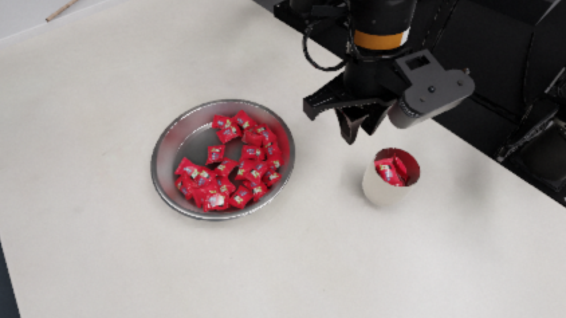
[request] Nearer to camera: the small steel cup near <381, 188>, or the steel bowl near <188, 144>?
[reply] the small steel cup
[request] Distance from camera to point <282, 176>: does it exceed 1000 millimeters? Answer yes or no.
[reply] no
[request] Which has more distance from the camera: point <399, 93> or point <244, 116>?
[reply] point <244, 116>
[request] Need depth of point <357, 83> from the camera.
[reply] around 304 millimeters
[request] Depth estimate for point <511, 102>, please.
[reply] around 623 millimeters
[request] Let me know whether point <420, 18> is farther from the camera than 300 millimeters. Answer yes or no.
[reply] yes
[request] Please tell me the depth of point <57, 0> as seen from the camera.
[reply] around 735 millimeters
[request] Distance of the small steel cup near <381, 188> relative to the steel bowl near <188, 144>?
[reply] around 336 millimeters
